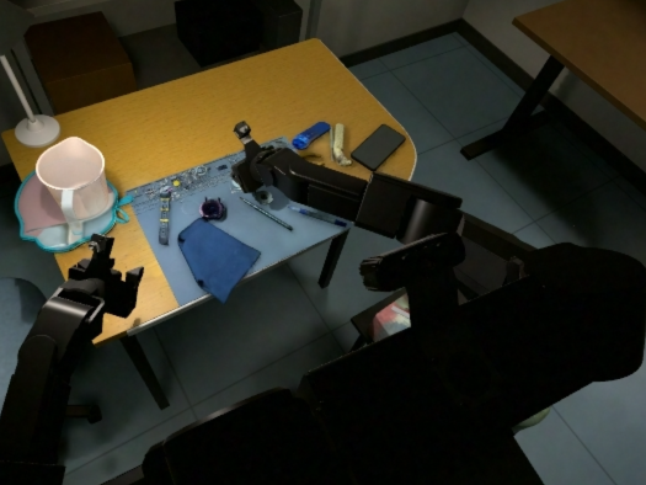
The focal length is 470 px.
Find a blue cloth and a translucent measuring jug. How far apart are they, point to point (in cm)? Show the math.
Blue cloth: pixel (222, 260), depth ≈ 100.0 cm
Translucent measuring jug: pixel (65, 161), depth ≈ 99.2 cm
Offset in the image plane ≈ 38.9 cm
Depth offset = 100.0 − 99.2 = 0.8 cm
Total distance = √(offset in the image plane² + depth offset²) = √(38.9² + 0.8²) = 38.9 cm
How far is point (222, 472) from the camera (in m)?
0.353
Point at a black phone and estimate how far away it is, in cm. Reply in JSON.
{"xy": [375, 152], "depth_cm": 120.6}
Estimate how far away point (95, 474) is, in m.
1.531
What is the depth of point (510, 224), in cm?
226.0
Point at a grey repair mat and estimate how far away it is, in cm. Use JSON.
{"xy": [277, 248], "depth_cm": 103.6}
